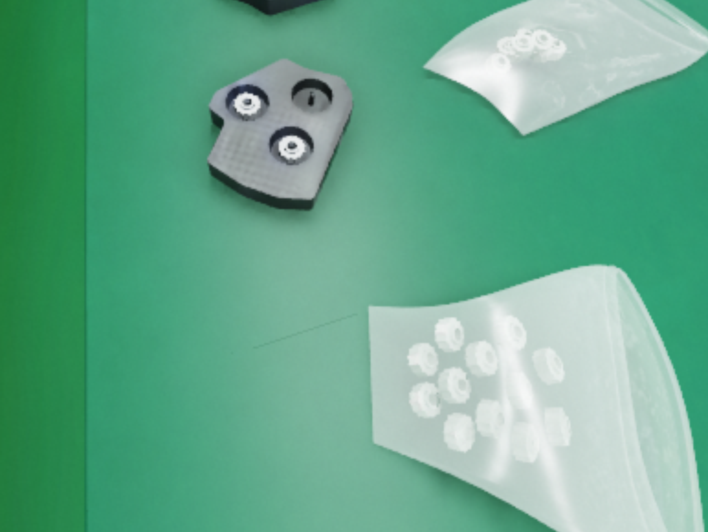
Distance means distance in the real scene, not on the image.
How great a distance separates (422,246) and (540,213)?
0.132ft

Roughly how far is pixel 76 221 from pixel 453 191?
11.4cm

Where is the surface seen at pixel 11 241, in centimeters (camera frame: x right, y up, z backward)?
(-9.7, 0.7, -12.5)

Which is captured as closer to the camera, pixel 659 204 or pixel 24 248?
pixel 24 248

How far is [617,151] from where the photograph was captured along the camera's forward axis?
6.40 inches

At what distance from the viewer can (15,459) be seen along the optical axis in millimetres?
109

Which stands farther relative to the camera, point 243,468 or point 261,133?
point 261,133

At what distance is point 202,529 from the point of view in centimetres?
10.9

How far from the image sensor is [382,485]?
0.12 m

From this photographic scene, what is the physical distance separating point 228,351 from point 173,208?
4.5 centimetres

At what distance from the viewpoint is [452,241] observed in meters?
0.14

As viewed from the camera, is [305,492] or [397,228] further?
[397,228]

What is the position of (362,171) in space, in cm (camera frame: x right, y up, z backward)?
(0.2, 3.0, -14.6)

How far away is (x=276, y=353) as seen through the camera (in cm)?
12.4

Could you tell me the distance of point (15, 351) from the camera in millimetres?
117

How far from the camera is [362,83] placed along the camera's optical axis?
0.513 feet

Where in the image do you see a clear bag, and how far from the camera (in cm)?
(518, 65), 15.8 cm

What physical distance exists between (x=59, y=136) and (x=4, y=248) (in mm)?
38
